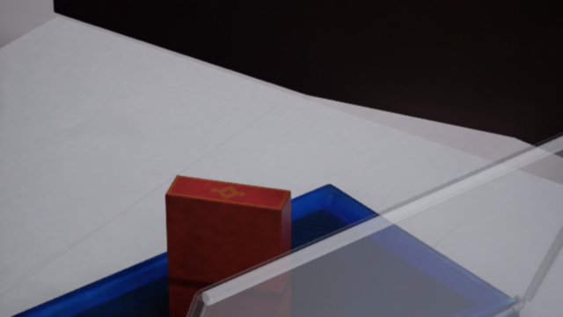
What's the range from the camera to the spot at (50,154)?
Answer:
27.5 in
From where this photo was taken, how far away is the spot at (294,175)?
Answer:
27.0 in
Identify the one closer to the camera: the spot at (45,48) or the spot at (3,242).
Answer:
the spot at (3,242)
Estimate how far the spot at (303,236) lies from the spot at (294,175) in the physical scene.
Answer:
2.6 in
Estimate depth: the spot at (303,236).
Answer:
24.5 in
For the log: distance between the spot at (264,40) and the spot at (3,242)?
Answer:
50.4 in
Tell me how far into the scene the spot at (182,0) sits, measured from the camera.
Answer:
77.3 in
